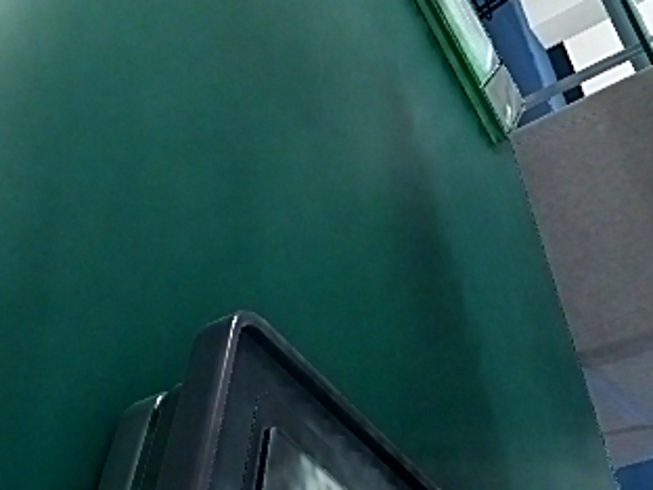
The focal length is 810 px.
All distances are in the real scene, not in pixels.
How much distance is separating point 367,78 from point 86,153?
144mm

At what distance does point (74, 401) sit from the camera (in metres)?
0.110

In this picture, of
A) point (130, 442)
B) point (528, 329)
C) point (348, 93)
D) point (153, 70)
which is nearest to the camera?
point (130, 442)

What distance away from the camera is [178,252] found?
140 mm

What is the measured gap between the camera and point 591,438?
0.306 m

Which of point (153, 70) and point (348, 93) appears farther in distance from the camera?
point (348, 93)

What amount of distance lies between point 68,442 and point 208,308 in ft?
0.132

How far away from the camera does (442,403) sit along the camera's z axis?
209mm

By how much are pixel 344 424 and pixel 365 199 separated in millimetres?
105

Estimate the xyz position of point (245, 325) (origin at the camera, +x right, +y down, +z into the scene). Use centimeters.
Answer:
(-1.1, 1.0, 10.6)

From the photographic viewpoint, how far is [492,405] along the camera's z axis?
0.238 metres

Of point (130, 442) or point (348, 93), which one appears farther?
point (348, 93)

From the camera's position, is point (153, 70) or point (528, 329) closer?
point (153, 70)

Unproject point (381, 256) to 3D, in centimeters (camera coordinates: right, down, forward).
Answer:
(1.4, 0.3, 21.3)

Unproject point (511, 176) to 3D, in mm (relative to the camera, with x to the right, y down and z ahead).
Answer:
(83, -31, 368)

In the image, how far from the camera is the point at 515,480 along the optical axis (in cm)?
23.0

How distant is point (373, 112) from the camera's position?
0.821 feet

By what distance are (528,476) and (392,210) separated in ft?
0.273

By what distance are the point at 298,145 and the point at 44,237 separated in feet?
0.298

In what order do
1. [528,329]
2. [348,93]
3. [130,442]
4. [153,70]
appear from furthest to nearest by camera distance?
[528,329]
[348,93]
[153,70]
[130,442]

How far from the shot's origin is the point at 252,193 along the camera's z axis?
0.169 m

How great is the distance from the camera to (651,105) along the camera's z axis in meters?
0.531

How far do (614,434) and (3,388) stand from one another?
72.7cm
